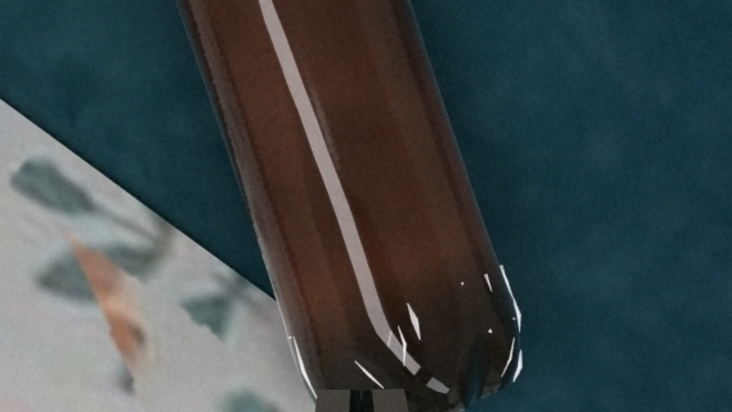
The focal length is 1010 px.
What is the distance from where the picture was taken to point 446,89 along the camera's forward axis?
29.3cm

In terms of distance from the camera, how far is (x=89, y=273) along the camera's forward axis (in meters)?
0.287

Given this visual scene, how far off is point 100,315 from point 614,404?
0.493 feet

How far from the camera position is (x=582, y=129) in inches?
11.51

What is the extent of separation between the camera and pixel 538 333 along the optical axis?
0.952 ft

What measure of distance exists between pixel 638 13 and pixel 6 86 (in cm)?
18.4

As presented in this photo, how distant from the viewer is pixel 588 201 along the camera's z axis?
292 mm

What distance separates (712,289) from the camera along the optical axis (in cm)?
29.1

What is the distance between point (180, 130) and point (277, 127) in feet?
0.209

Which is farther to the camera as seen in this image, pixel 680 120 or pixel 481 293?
pixel 680 120

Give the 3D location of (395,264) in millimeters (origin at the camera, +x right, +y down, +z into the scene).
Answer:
(7, 14, 233)

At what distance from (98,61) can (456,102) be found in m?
0.104

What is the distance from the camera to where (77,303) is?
0.287 m

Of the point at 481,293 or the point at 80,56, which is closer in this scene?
the point at 481,293

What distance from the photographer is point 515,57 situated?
293 millimetres

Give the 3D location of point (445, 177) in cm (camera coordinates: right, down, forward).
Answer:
(1.9, -0.7, 24.3)

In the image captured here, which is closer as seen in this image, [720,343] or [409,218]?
[409,218]

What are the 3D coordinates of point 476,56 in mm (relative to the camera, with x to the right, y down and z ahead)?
(32, -43, 293)

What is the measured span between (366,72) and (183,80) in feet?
0.252

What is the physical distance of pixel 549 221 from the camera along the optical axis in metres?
0.291
